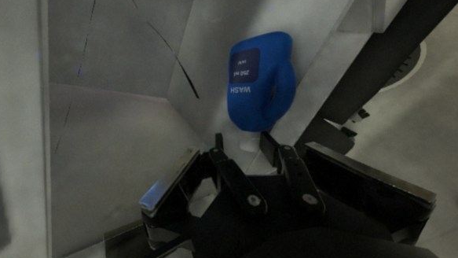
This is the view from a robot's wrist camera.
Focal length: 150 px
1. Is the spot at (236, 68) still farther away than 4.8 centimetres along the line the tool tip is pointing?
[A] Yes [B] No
[B]
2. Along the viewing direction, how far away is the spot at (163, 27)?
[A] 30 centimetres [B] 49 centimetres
[A]
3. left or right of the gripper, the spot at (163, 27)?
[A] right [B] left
[B]
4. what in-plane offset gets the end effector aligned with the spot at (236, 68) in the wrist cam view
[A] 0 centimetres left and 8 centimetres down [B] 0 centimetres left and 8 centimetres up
[B]
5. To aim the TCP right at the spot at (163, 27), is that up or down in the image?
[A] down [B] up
[B]
